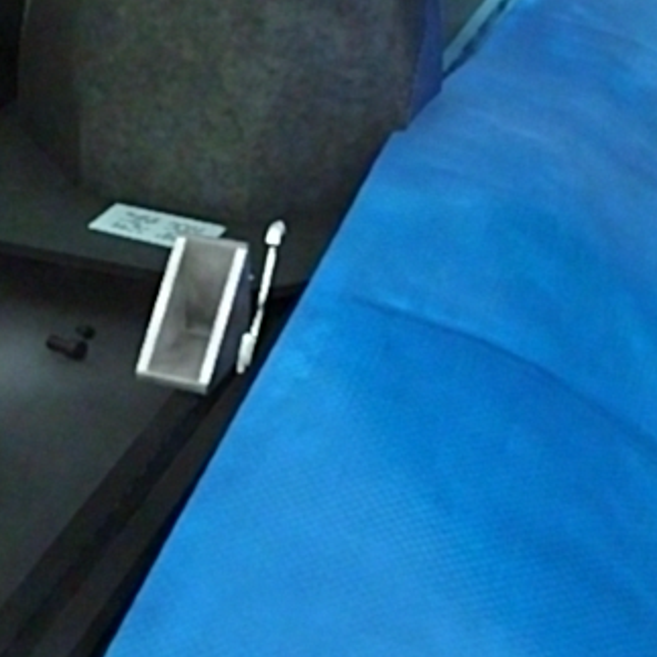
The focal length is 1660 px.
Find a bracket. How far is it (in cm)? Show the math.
Location: (206, 330)
Edges: (187, 390), (223, 238)
Apparent span = sqrt((223 - 187)**2 + (390 - 238)**2) = 156 px
Actual span ~ 3.9 cm
Distance from the camera = focal length * actual span / apparent span = 1660 * 3.9 / 156 = 41.5 cm
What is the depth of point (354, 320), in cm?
42.1
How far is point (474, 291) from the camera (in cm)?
44.3
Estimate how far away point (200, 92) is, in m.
0.472
